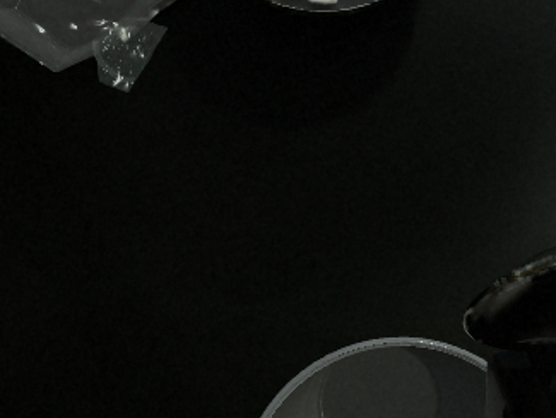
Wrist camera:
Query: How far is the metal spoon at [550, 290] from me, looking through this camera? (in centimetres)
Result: 13.6 cm
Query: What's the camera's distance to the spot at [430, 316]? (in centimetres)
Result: 43.3 cm
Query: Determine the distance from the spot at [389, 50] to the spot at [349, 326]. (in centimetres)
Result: 13.8 cm
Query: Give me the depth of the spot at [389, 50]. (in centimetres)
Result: 43.9 cm
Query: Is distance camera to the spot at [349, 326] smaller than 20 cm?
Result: no
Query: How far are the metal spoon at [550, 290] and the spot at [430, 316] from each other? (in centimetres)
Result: 30.1 cm
